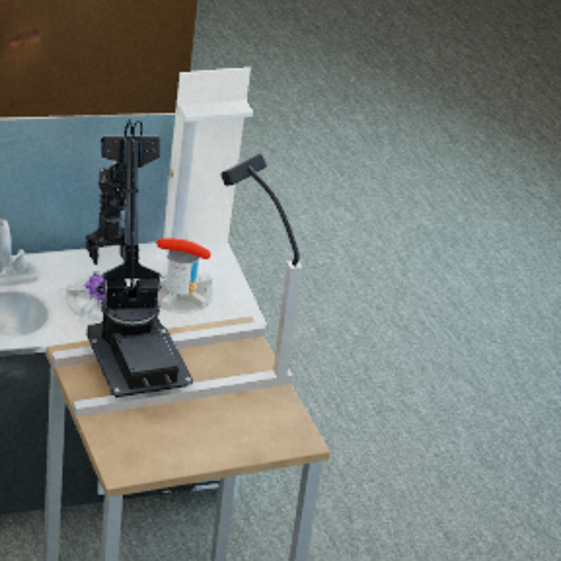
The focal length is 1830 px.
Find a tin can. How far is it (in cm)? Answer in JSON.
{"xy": [176, 267], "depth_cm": 359.1}
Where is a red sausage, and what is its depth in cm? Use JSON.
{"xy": [176, 242], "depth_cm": 359.2}
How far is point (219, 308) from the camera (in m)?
3.63
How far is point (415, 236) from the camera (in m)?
4.72
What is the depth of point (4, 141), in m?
3.58
